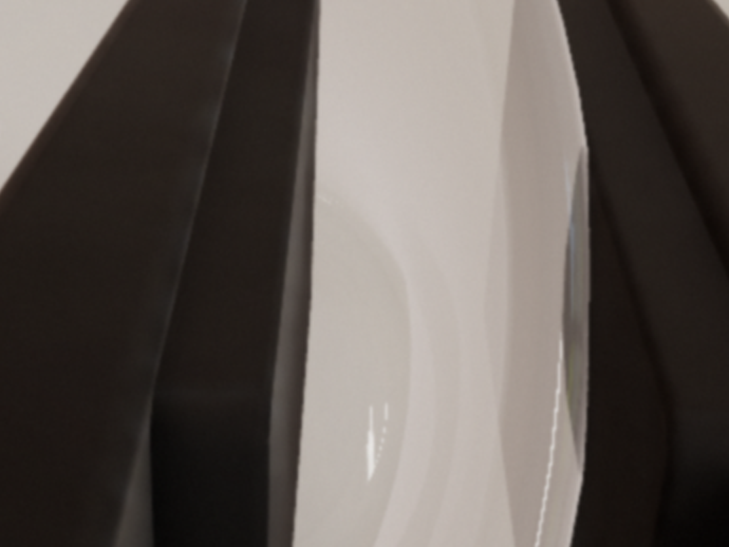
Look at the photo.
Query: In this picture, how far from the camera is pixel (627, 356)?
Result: Close to 1.6 inches.
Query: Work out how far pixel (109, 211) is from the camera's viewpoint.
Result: 1.6 inches.
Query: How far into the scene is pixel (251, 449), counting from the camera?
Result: That's 1.4 inches.
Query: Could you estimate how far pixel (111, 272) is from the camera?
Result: The depth is 1.5 inches.
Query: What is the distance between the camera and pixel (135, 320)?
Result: Looks like 1.4 inches.
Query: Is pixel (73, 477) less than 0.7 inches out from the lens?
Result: no
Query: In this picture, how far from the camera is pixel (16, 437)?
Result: Depth: 1.3 inches.
